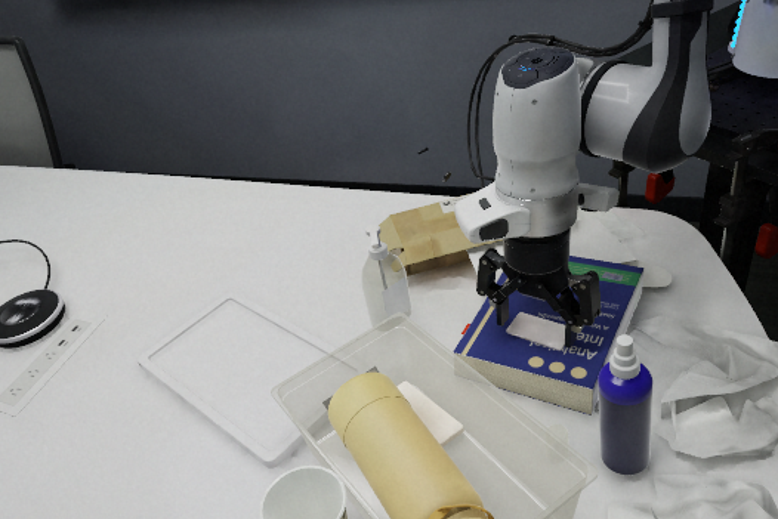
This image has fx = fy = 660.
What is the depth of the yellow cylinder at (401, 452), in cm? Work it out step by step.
Real size: about 8.6 cm
Opposite edges: (366, 479), (430, 432)
Size in pixels = sqrt((430 - 366)^2 + (479 - 432)^2) = 79 px
Distance = focal length * real size / size in pixels = 660 * 8.6 / 79 = 71.8 cm
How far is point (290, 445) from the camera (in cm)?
83.2
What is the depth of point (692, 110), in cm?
62.5
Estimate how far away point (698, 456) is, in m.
0.708
